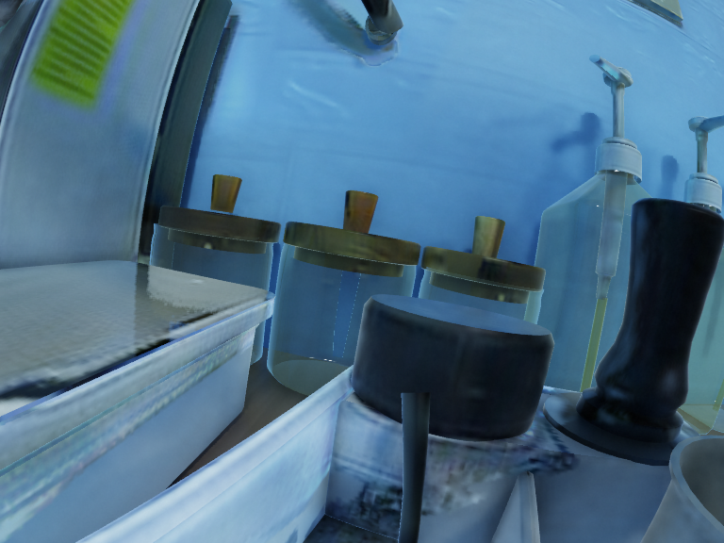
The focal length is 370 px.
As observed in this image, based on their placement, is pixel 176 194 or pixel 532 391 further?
pixel 176 194

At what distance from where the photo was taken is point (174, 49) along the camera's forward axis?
0.675ft

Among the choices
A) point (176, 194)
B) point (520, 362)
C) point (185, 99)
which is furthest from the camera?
point (176, 194)

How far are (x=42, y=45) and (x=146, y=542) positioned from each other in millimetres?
201

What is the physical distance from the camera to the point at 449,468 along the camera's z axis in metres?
0.095

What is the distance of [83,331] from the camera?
0.259ft

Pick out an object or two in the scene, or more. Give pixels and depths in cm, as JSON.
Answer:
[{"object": "black tamper", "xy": [662, 245], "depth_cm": 8.6}, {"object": "black coffee leveller", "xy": [467, 370], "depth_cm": 9.1}, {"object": "jar lid", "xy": [266, 231], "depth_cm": 23.6}]

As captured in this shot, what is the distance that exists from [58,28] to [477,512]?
0.268m

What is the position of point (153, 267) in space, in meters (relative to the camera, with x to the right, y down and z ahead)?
(-0.125, -0.003, 0.196)

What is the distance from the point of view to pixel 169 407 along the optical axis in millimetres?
104

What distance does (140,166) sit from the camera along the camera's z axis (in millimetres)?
211

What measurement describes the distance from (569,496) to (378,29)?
31.5 centimetres

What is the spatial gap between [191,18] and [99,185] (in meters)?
0.146

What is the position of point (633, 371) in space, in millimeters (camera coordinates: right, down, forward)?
(87, 32, 92)

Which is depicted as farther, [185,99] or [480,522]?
[185,99]

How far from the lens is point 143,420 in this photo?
0.089 metres

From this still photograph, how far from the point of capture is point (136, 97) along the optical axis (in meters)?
0.186

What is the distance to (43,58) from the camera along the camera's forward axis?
107mm
